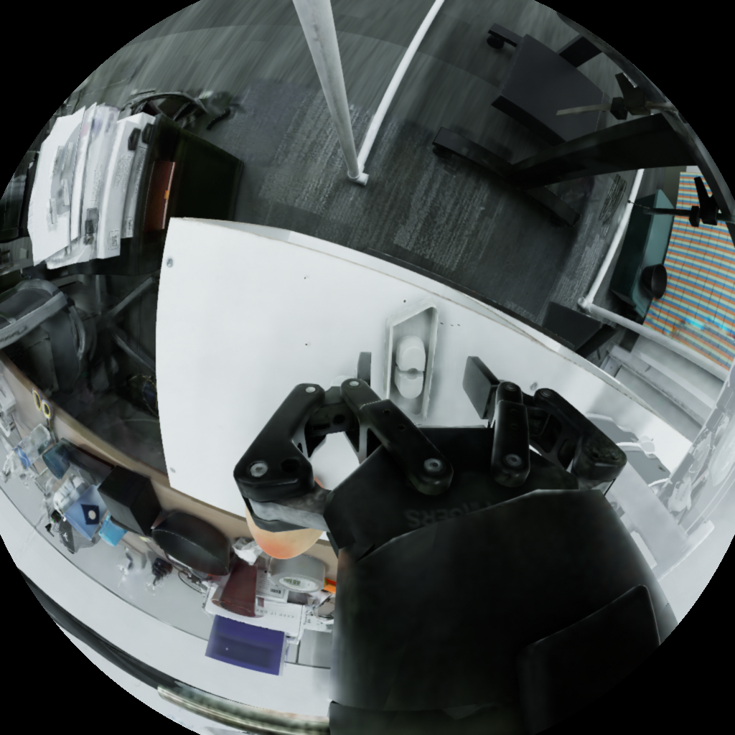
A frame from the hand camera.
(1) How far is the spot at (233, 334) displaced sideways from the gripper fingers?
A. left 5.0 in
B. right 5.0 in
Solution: A
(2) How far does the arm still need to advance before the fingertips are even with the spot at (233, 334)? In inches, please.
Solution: 0.7 in
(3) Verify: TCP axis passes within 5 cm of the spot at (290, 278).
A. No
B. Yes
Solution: A
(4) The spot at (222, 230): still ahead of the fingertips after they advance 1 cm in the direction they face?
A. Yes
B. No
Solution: A
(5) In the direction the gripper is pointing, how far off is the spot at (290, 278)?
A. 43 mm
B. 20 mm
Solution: B
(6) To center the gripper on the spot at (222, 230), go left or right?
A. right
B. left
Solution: B
